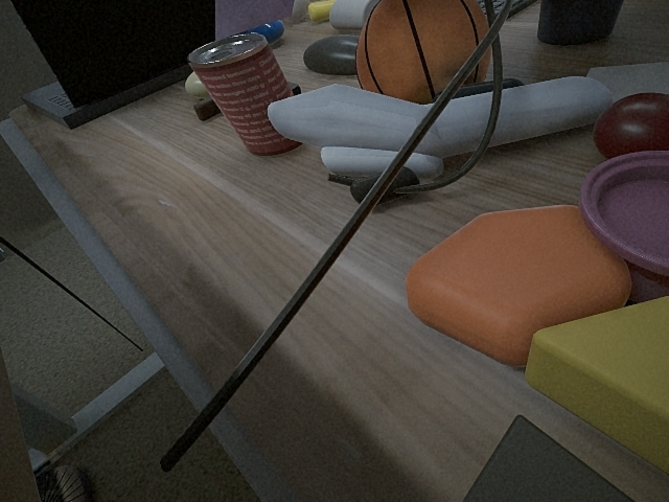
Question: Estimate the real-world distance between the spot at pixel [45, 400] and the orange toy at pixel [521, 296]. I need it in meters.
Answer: 1.39 meters.

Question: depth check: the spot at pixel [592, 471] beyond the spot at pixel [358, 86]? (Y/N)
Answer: N.

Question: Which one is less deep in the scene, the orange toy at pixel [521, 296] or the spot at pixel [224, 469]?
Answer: The orange toy at pixel [521, 296].

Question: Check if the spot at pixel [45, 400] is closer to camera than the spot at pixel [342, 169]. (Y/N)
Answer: N.

